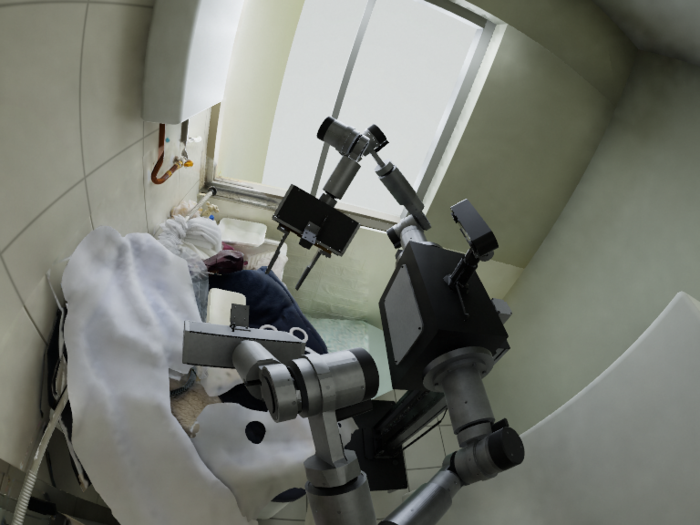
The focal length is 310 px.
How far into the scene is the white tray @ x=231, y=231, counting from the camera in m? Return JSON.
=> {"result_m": 1.408}
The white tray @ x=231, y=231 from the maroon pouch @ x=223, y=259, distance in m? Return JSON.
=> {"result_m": 0.646}
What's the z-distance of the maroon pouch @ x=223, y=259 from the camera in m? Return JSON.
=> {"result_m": 0.817}
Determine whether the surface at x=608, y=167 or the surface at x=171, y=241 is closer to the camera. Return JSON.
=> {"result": "surface at x=171, y=241"}
